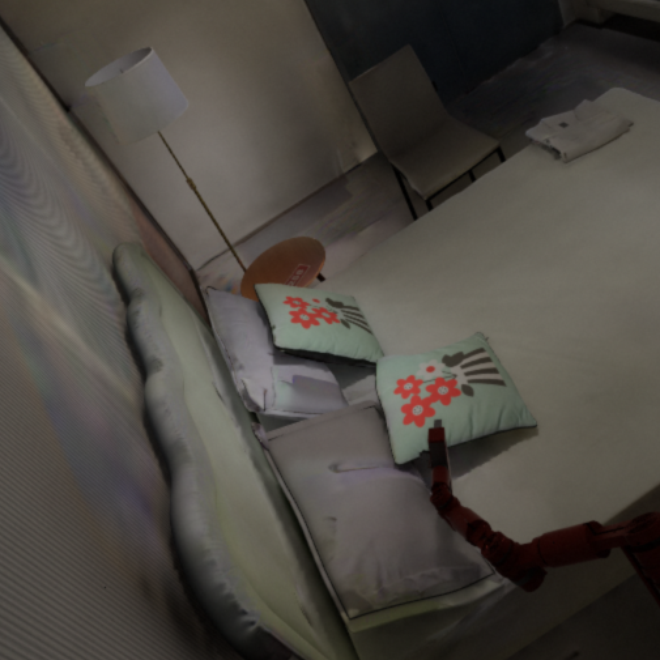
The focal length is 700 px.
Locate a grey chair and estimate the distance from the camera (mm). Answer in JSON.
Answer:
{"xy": [408, 107], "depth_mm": 3428}

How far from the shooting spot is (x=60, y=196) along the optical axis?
2.42 meters

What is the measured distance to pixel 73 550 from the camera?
1091 millimetres

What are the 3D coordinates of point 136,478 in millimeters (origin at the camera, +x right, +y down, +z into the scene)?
(-415, 319, 1512)

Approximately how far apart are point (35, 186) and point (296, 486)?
48.83 inches

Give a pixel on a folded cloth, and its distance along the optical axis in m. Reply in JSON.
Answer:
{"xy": [591, 133], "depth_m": 2.710}

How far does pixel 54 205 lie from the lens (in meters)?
2.25

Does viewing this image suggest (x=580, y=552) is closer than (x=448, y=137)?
Yes

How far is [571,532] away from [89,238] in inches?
72.72

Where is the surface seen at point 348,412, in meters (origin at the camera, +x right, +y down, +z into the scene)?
(0.058, 0.264, 2.272)

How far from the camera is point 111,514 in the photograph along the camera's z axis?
129.4cm

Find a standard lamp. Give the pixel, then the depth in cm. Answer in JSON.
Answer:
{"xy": [128, 116], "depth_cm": 299.5}

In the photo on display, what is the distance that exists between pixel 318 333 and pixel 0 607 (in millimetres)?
1574

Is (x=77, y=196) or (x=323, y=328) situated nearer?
(x=323, y=328)

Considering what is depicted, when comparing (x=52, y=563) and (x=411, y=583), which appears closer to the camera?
(x=52, y=563)

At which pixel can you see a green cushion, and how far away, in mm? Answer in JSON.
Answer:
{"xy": [431, 382], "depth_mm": 2111}

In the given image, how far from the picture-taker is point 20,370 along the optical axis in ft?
4.22

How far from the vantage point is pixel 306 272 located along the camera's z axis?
3.22 m

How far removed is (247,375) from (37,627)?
1.38 metres

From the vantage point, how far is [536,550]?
1.39 metres

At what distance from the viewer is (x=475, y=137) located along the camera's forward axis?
3.29 meters
